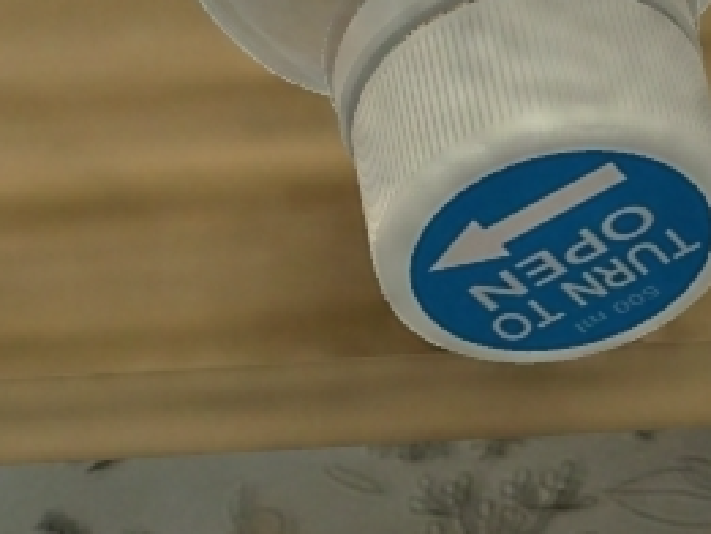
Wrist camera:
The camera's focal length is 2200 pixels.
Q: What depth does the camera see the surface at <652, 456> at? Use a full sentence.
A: From where the picture was taken, the surface at <652, 456> is about 457 millimeters away.
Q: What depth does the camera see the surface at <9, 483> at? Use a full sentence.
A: From where the picture was taken, the surface at <9, 483> is about 462 millimeters away.
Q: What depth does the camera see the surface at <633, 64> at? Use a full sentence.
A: From where the picture was taken, the surface at <633, 64> is about 169 millimeters away.
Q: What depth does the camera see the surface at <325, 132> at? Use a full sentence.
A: From where the picture was taken, the surface at <325, 132> is about 226 millimeters away.
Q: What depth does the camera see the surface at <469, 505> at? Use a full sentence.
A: From where the picture was taken, the surface at <469, 505> is about 452 millimeters away.
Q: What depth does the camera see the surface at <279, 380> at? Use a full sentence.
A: From where the picture was taken, the surface at <279, 380> is about 209 millimeters away.
